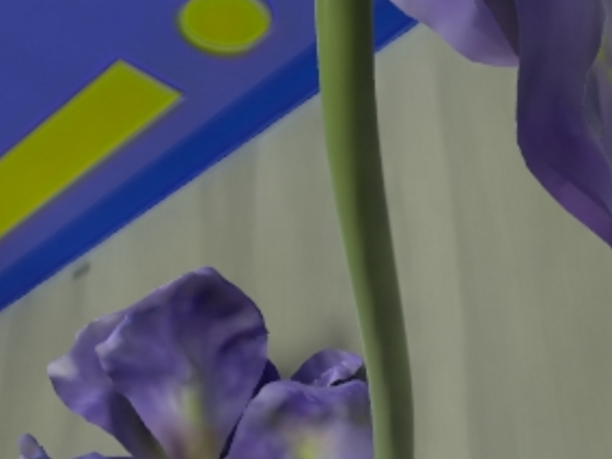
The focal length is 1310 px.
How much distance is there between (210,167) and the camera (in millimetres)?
593

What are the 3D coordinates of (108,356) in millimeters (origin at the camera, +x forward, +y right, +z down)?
(418, -63, 40)

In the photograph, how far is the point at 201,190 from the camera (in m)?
0.59

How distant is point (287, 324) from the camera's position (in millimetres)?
504

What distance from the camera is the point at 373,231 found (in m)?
0.10

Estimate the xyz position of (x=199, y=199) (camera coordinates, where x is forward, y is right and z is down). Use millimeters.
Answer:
(586, -47, -13)

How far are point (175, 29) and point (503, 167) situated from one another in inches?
5.86

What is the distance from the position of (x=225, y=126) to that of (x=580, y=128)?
1.557 feet

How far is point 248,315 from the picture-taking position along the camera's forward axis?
17.01 inches

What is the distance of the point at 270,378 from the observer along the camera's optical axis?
18.14 inches

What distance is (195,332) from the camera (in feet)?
1.41

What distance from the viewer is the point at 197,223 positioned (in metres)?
0.58

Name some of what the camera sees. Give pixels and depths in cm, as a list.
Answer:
- purple iris (606, 42): 11.7 cm
